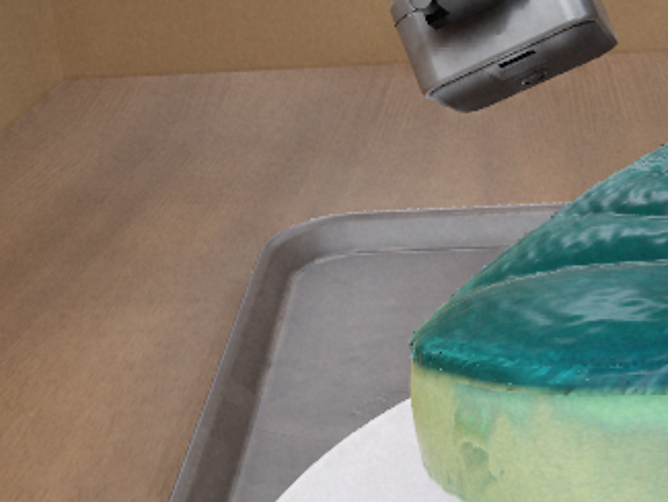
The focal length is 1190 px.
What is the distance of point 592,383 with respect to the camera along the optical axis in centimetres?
13.5

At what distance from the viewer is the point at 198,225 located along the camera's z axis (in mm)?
671

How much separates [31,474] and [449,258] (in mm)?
237

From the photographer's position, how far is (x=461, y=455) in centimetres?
14.8

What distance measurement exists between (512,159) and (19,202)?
304 mm

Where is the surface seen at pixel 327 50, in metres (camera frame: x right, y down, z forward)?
(-0.005, -0.165, 0.972)

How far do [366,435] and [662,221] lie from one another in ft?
0.249

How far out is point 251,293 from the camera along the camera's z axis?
53.9 cm

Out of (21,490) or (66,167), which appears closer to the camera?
(21,490)

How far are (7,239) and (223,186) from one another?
132 mm

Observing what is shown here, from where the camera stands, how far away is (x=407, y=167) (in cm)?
73.4

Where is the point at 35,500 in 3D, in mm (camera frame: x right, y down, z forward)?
(-107, 89, 435)

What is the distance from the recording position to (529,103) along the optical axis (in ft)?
2.758

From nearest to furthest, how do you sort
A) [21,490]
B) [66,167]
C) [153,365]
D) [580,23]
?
[580,23] → [21,490] → [153,365] → [66,167]

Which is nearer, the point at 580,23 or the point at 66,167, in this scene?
the point at 580,23

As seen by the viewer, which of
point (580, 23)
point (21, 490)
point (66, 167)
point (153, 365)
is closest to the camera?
point (580, 23)

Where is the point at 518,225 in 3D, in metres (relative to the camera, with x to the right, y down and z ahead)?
(0.095, -0.013, 0.604)

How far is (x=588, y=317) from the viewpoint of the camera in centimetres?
14.2

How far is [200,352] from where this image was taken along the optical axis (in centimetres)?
53.0

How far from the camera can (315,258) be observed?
23.80 inches

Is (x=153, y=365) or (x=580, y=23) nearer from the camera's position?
(x=580, y=23)

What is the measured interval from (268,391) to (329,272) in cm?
11.6

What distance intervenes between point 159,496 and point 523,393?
1.023 feet
